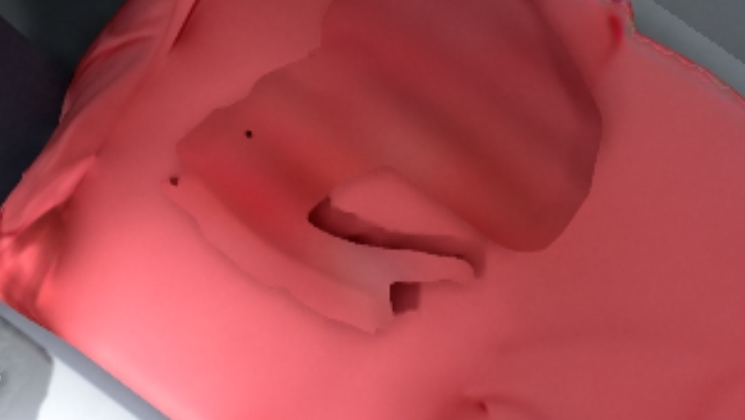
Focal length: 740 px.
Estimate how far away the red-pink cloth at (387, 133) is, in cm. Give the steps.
Actual size ≈ 18.0 cm
Opposite edges: (304, 56), (514, 251)
Apparent size = √((514 − 304)² + (251 − 56)²) = 287 px
Distance = focal length × actual size / apparent size = 740 × 18.0 / 287 = 46.4 cm
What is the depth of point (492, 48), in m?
0.480
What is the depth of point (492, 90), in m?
0.477
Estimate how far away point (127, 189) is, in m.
0.437
